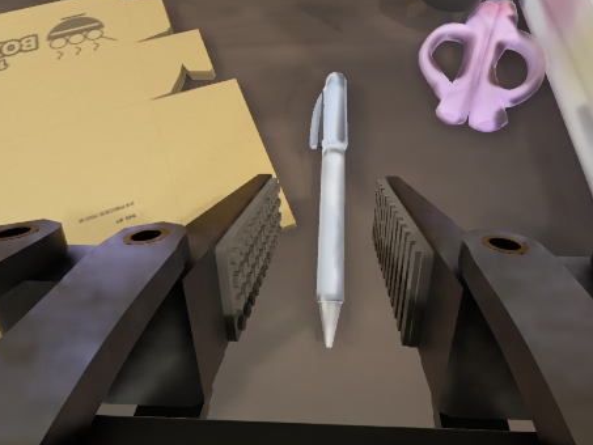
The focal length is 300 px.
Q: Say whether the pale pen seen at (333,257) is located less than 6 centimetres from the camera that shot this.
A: nope
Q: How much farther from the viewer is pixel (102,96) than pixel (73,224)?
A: 3.2 centimetres
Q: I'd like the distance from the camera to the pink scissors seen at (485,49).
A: 17.6 centimetres
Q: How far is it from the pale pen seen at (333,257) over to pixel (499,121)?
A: 12.0 centimetres
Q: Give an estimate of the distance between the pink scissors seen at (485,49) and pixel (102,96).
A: 23.3 centimetres
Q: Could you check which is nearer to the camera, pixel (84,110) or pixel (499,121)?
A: pixel (499,121)
